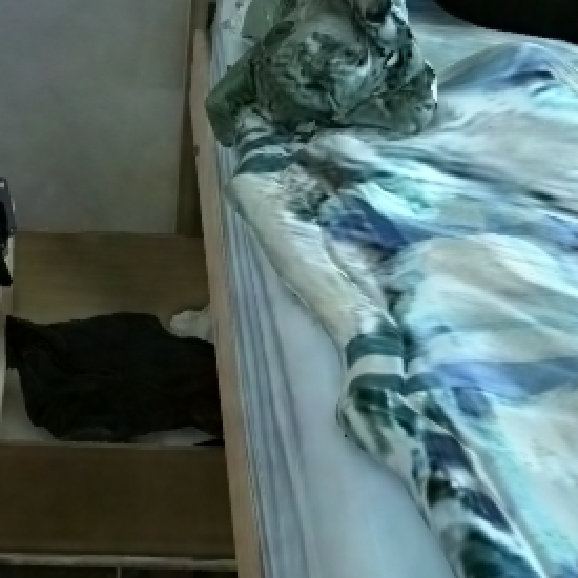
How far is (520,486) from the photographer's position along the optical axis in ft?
4.91

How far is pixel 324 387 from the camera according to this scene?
65.61 inches

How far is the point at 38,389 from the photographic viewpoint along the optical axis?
2.61m

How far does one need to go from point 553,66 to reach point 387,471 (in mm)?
661

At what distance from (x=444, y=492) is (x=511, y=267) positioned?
0.37m

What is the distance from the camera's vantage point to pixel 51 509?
2.33 m

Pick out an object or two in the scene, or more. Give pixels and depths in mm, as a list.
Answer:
- green clothing [324, 64]: 2060 mm

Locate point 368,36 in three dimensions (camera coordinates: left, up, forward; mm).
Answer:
(-79, 248, 2058)

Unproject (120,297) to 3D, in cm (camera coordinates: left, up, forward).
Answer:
(23.0, -1.2, 286.3)

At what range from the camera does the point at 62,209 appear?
3.08 meters

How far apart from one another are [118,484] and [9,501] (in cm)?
12.3

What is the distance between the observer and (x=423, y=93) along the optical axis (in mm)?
2017

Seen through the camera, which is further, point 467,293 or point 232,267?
point 232,267

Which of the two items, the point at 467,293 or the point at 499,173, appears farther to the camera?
the point at 499,173

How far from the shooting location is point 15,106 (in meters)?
3.00

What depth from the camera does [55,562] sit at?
234.8 cm

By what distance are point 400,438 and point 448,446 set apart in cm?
3.9
